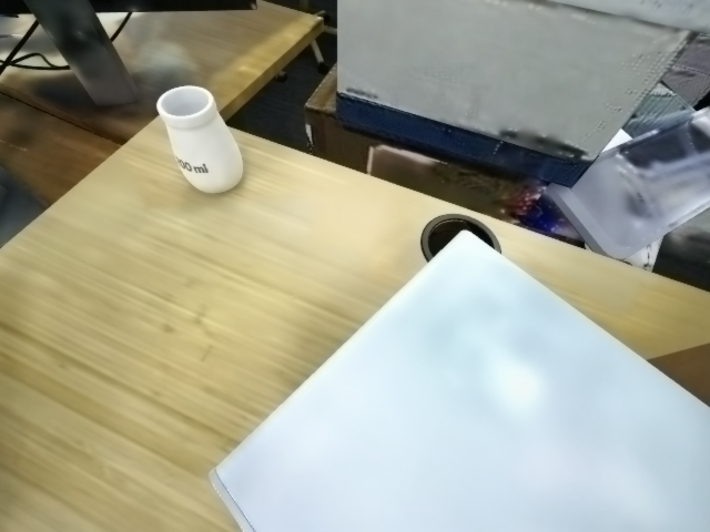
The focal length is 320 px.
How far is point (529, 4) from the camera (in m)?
0.425
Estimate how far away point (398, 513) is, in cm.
11.4
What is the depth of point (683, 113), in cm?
89.4
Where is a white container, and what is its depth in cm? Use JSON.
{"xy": [195, 120], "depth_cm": 31.0}
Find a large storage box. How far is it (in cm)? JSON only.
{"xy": [521, 101], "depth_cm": 51.9}
